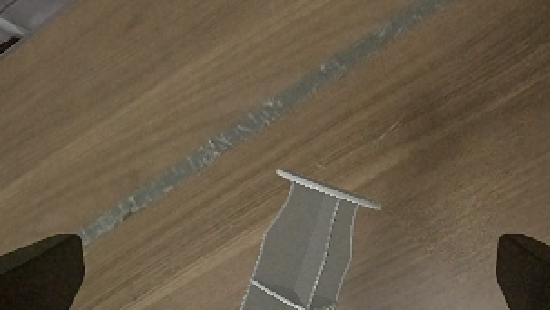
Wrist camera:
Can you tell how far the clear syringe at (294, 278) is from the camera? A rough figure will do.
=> 19 cm
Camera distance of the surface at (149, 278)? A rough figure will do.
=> 37 cm
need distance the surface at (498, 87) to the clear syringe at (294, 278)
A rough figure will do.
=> 19 cm
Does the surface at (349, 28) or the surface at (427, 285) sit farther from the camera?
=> the surface at (349, 28)
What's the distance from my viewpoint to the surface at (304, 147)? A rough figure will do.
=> 32 cm
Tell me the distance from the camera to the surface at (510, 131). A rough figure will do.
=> 26 cm
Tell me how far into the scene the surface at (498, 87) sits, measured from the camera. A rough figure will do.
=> 27 cm
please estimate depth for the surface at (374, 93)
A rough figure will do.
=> 30 cm
